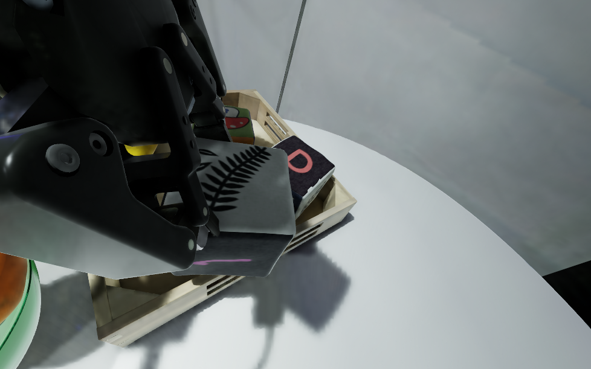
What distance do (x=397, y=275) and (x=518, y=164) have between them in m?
0.483

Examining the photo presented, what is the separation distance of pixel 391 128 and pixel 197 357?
662mm

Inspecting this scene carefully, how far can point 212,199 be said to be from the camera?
12.3 centimetres

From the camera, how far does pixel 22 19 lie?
0.043 metres

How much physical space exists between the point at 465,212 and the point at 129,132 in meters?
0.566

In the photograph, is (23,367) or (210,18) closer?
(23,367)

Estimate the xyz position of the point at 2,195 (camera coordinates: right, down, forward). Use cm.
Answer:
(-4.6, 0.2, 3.4)

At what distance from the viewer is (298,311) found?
242mm

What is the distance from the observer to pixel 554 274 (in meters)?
0.601

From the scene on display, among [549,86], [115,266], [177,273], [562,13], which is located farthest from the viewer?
[549,86]

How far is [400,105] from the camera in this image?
59.4 centimetres

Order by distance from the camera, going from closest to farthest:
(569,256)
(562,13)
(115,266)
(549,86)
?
(115,266) → (562,13) → (549,86) → (569,256)

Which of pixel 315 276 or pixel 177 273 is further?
pixel 315 276

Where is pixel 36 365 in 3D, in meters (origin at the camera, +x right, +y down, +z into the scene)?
(-0.196, 0.137, 0.168)

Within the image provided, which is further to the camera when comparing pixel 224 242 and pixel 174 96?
pixel 224 242

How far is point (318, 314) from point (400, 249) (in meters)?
0.173

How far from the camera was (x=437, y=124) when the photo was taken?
1.867 ft

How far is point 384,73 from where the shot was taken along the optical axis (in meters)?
0.576

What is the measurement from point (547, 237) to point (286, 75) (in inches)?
34.69

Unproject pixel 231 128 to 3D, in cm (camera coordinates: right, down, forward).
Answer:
(-8.4, -7.4, 28.3)

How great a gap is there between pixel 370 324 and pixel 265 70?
2.632 ft

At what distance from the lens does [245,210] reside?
125mm

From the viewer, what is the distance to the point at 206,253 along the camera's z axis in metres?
0.129
